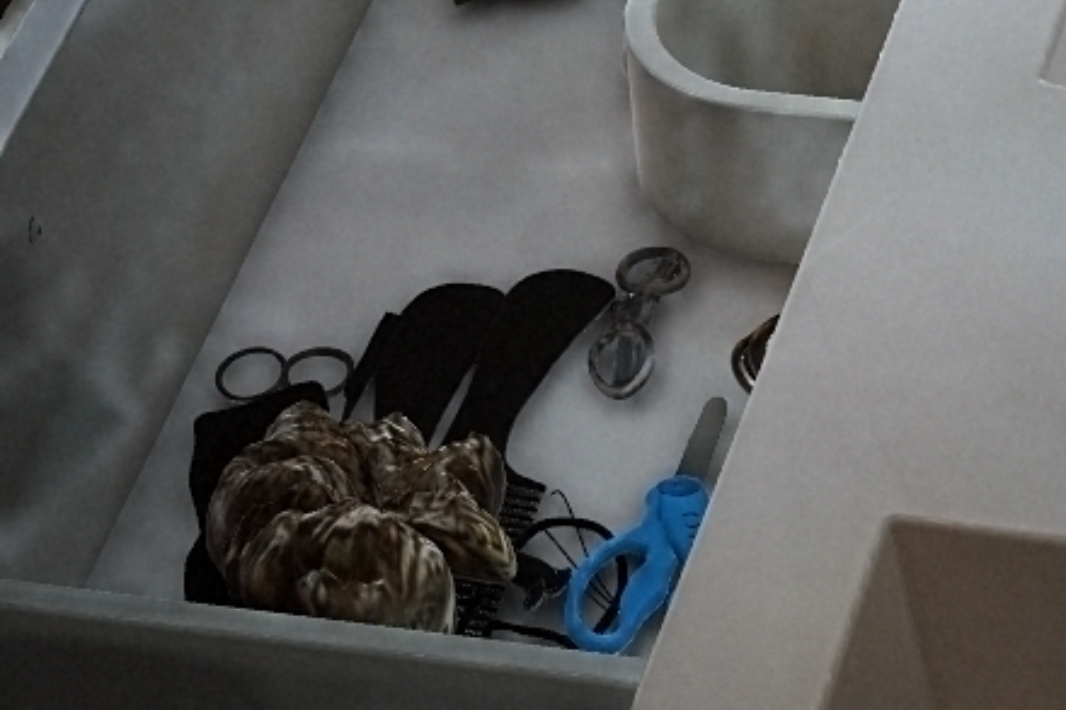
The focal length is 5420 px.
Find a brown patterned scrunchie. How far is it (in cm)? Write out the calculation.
Location: (391, 541)
Opposite edges: (211, 496), (506, 533)
Size in the image = sqrt((506 - 211)^2 + (533 - 496)^2) = 297 px
Physical size ≈ 9.9 cm
Depth = focal length * physical size / size in the image = 5420 * 9.9 / 297 = 180.7 cm
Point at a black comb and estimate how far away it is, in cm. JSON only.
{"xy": [405, 388], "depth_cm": 191.4}
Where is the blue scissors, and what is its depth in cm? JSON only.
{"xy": [672, 510], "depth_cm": 185.1}
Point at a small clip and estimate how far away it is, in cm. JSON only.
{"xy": [631, 340], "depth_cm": 192.5}
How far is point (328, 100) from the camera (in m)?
2.055
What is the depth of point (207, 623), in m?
1.734
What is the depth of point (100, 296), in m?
1.838
